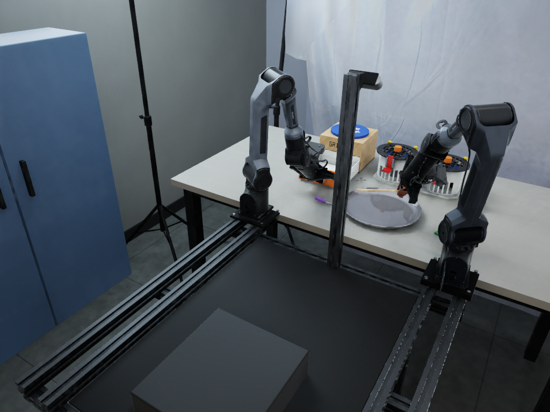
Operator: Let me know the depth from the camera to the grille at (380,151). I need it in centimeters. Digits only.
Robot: 162
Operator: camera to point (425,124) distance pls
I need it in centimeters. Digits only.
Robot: 182
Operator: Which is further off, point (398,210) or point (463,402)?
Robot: point (463,402)
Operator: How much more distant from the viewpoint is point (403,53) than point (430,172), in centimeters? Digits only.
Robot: 49
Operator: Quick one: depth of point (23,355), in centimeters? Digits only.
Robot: 186
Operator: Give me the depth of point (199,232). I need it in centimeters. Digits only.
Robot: 177
